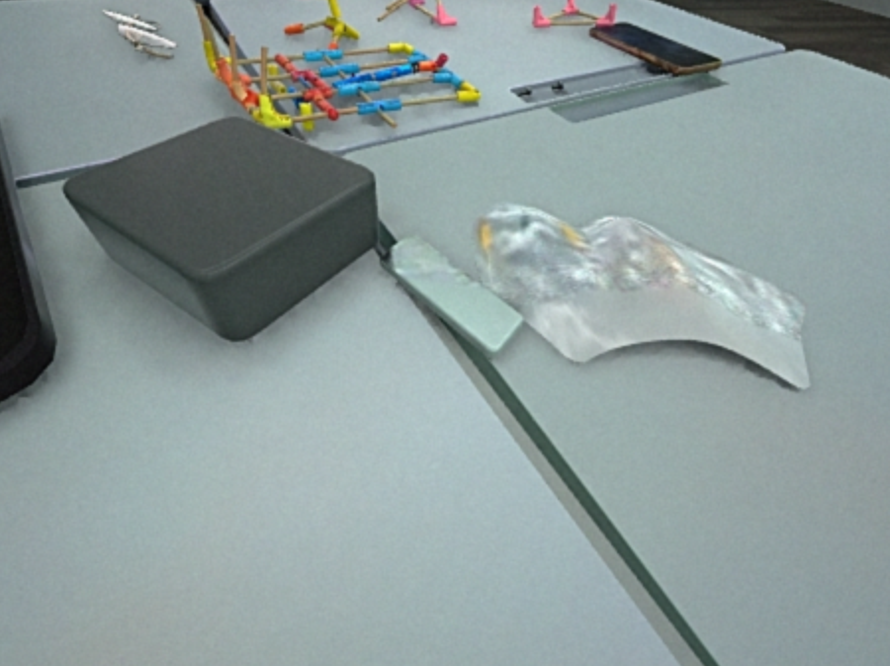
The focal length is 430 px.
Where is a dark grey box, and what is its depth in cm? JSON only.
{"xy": [277, 218], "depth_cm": 21.5}
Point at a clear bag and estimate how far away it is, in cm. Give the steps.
Location: (651, 281)
Edges: (476, 273), (804, 315)
Size in pixels = √((804 - 476)² + (315 - 273)²) = 331 px
Physical size ≈ 19.9 cm
Distance from the camera = focal length × physical size / size in pixels = 430 × 19.9 / 331 = 25.9 cm
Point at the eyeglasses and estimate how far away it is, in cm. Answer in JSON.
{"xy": [145, 34], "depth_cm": 47.2}
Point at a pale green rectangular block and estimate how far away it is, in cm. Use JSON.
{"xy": [436, 289], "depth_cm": 24.7}
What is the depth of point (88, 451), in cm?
18.4
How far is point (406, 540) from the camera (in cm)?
16.8
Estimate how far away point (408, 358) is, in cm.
22.4
